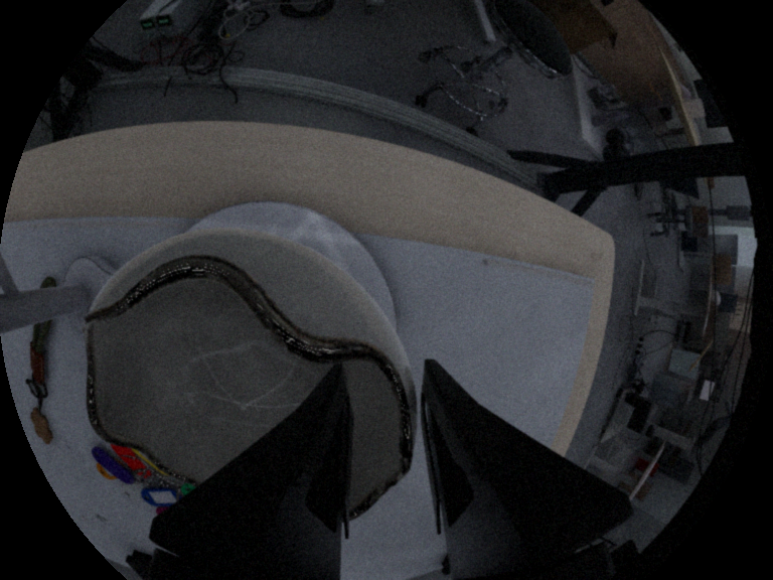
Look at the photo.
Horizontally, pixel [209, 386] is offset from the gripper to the left.
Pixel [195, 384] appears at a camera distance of 12.0 cm.
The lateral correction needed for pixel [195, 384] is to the left.
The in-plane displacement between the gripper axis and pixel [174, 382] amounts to 11.4 cm to the left and 2.2 cm down.
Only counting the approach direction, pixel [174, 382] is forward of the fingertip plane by 0.7 cm.
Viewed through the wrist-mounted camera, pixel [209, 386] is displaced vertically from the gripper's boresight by 3.5 cm down.
